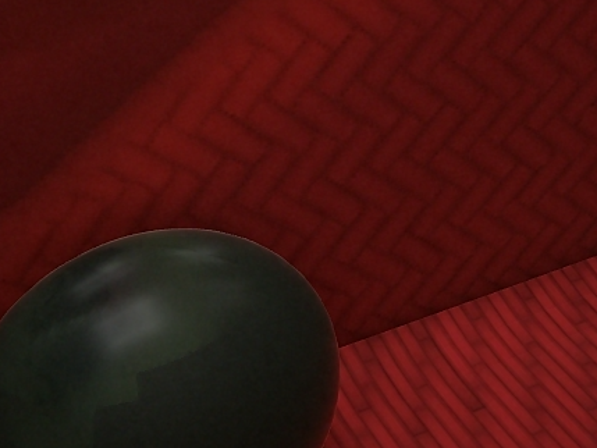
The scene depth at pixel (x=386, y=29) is 19 cm.
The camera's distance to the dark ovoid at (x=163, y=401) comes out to 14 cm.
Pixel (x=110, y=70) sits 17 cm from the camera.
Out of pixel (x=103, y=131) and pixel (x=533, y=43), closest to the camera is pixel (x=103, y=131).
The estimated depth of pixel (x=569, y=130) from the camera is 23 cm.
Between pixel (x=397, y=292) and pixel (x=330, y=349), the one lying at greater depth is pixel (x=397, y=292).
